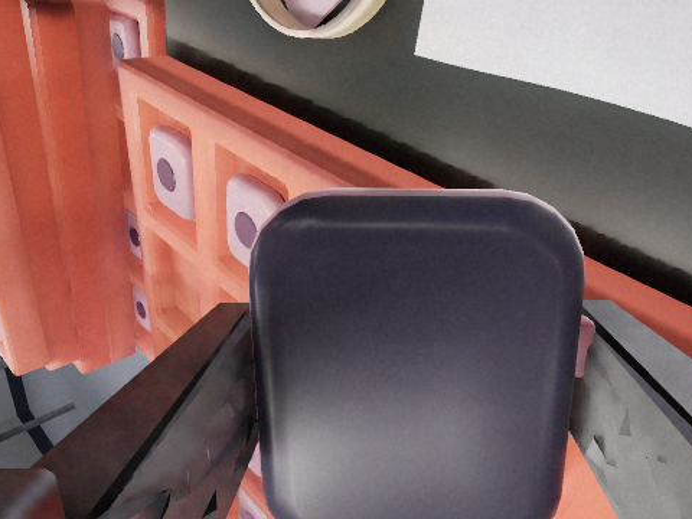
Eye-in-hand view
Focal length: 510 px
**Camera-to-beige ring located at (346, 25) range?**
0.181 m.

**Find the depth of the spot at pixel (268, 182).**
0.231 m.

**What is the depth value of the watch located at (483, 342)?**
0.053 m.

**How far are the watch located at (483, 342) and the beige ring located at (346, 25) from each other?**
0.158 m.

